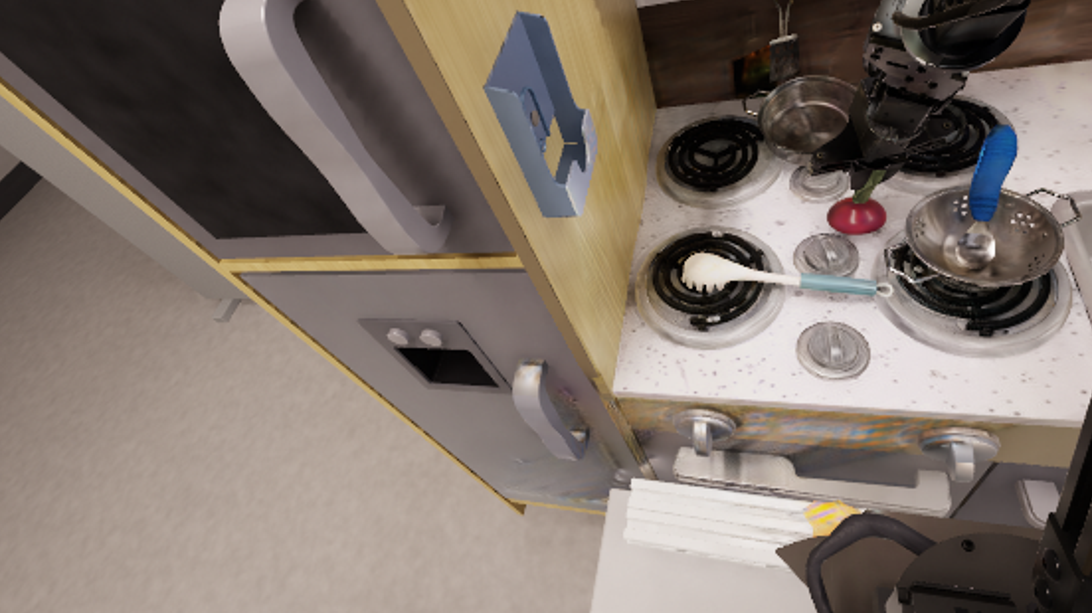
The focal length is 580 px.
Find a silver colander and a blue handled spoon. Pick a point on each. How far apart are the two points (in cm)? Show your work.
Silver colander: at (930, 254), depth: about 46.2 cm
Blue handled spoon: at (984, 186), depth: about 44.4 cm
Gap across the image: about 5.9 cm
Depth gap = 46.2 - 44.4 = 1.8 cm
Distance = sqrt(gap across the image^2 + depth gap^2) = sqrt(5.9^2 + 1.8^2) = 6.2 cm
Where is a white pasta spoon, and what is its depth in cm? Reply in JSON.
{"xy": [715, 269], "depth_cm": 50.4}
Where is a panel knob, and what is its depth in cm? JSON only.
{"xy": [946, 451], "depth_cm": 45.4}
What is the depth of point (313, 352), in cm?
148.4
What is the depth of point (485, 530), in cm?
107.7
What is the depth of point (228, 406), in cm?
145.8
